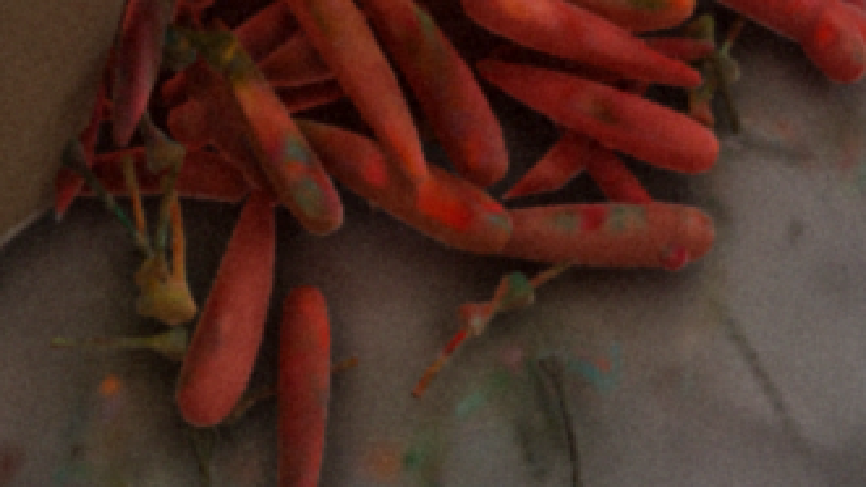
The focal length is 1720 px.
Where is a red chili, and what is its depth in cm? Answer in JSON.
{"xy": [231, 302], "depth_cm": 34.2}
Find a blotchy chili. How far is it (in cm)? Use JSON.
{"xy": [600, 242], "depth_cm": 35.8}
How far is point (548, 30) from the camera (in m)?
0.36
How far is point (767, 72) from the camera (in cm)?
39.3
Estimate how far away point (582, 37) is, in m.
0.36
